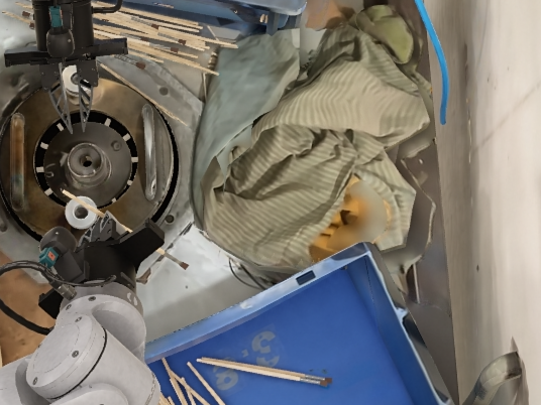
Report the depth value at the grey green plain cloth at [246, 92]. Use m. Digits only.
1.72
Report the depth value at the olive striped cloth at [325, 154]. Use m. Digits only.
1.69
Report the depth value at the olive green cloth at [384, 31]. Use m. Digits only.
1.75
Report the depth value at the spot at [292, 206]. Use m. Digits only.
1.68
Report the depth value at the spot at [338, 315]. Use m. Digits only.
1.69
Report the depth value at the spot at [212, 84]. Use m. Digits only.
1.74
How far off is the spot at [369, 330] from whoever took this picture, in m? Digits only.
1.68
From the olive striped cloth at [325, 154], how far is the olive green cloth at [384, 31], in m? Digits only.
0.19
